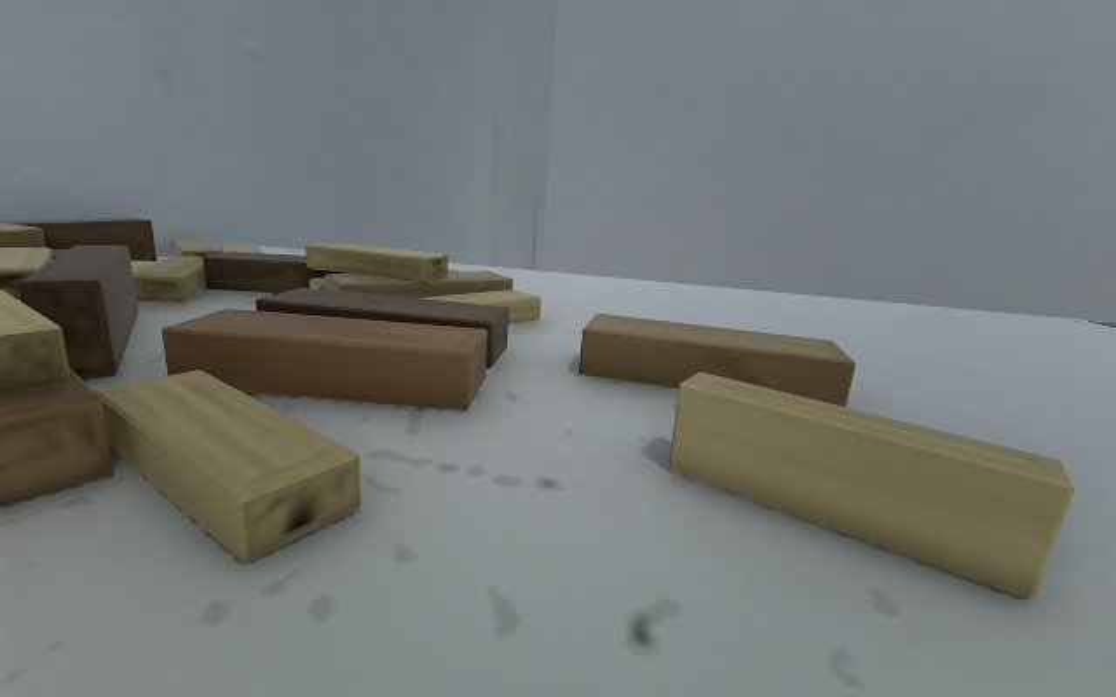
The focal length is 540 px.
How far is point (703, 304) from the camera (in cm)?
26.7
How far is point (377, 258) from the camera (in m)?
0.195
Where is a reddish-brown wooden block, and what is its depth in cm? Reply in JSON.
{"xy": [340, 354], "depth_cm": 11.4}
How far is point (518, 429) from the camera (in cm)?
11.0
